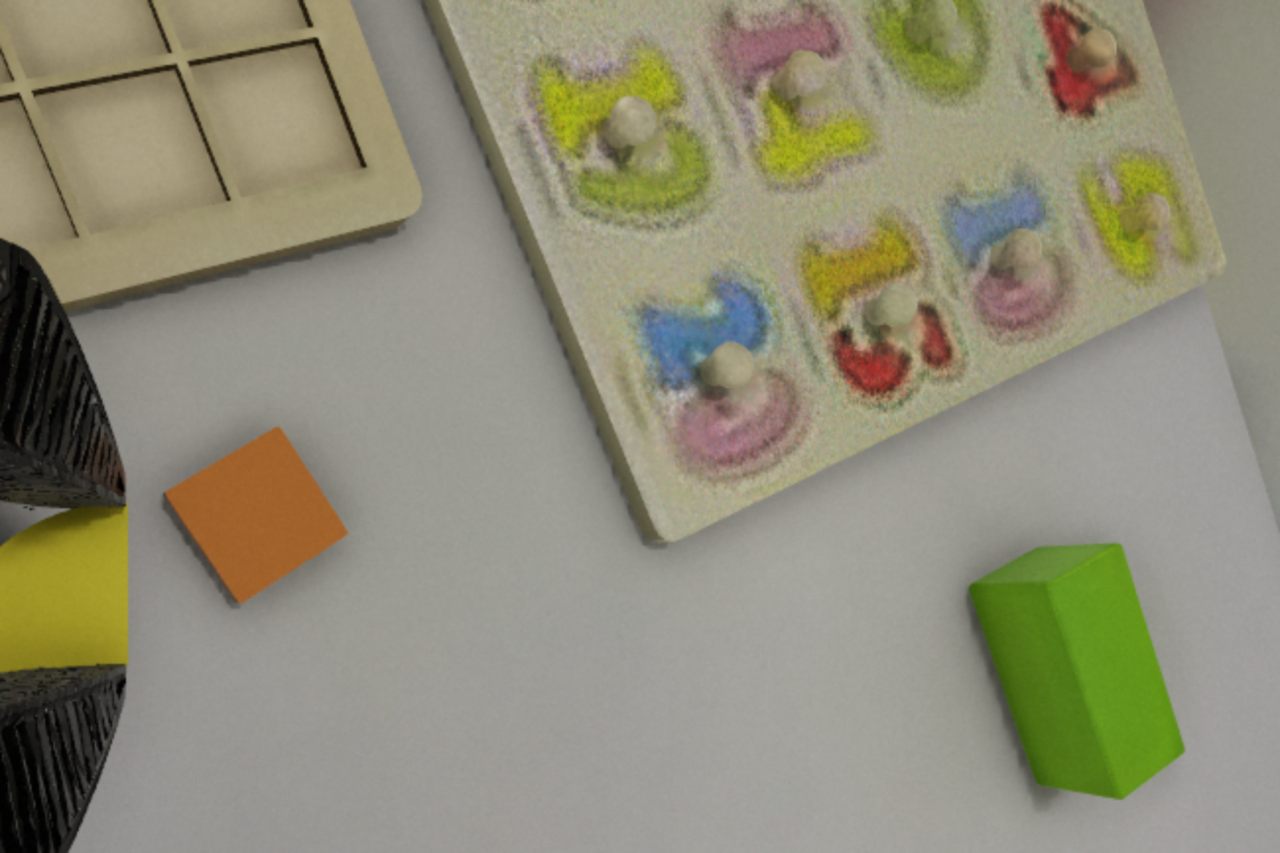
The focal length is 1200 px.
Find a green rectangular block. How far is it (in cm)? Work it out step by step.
Location: (1048, 649)
Opposite edges: (1038, 547), (1122, 799)
Apparent size = sqrt((1122 - 1038)^2 + (799 - 547)^2) = 266 px
Real size ≈ 7.1 cm
Depth = focal length * real size / apparent size = 1200 * 7.1 / 266 = 32.0 cm
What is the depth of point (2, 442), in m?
0.141
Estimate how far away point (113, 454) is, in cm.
18.0
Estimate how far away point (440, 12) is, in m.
0.266
